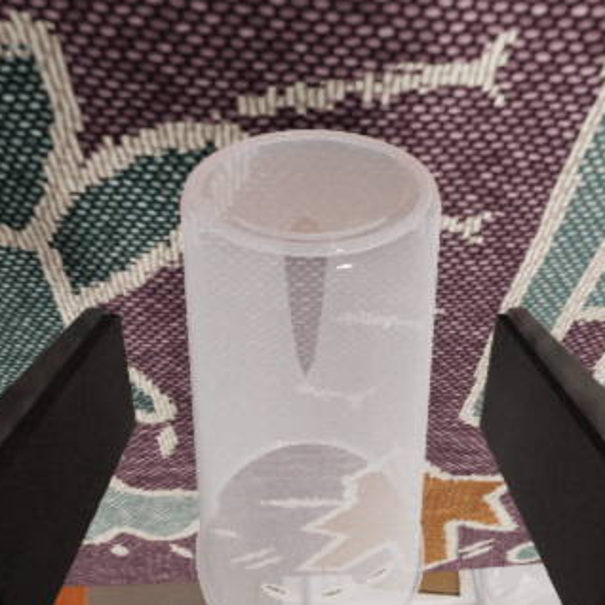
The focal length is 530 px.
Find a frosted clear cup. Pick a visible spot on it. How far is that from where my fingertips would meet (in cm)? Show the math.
Where the fingertips would meet: pixel (306, 371), depth ≈ 11.3 cm
Frosted clear cup: pixel (276, 552), depth ≈ 12.8 cm
Ahead = object depth - fingertip depth = 12.8 - 11.3 = 1.5 cm
Right of the fingertips ≈ -0.7 cm
Down from the fingertips ≈ 4.7 cm
Straight-line distance = √(ahead² + right² + down²) = √(1.5² + (-0.7)² + 4.7²) = 5.0 cm
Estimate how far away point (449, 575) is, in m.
1.336
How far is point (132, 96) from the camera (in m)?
0.112
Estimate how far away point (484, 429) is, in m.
0.115
